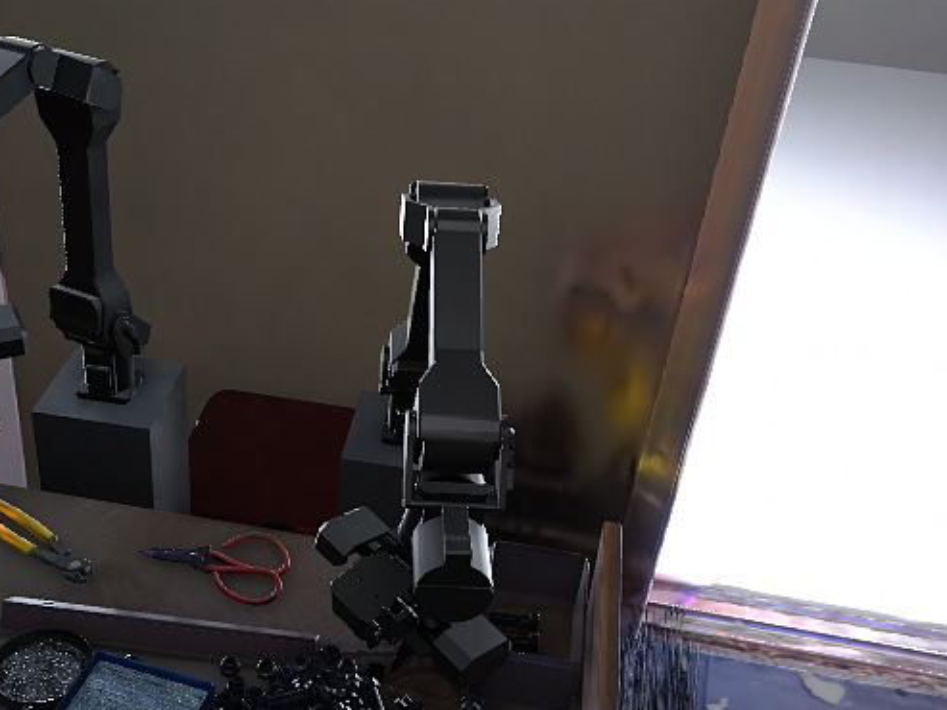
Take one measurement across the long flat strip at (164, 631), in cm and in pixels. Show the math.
True size ≈ 28.6 cm
Edge pixels: (2, 611), (314, 651)
Size in the image = √((314 - 2)² + (651 - 611)²) = 315 px
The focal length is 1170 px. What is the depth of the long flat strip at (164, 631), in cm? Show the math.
Distance from the camera = focal length × true size / size in the image = 1170 × 28.6 / 315 = 106.2 cm
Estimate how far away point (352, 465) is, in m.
1.312
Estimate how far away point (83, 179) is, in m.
1.201
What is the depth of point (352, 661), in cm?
104.4
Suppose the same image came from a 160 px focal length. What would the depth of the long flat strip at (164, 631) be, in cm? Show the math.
Distance from the camera = focal length × true size / size in the image = 160 × 28.6 / 315 = 14.5 cm
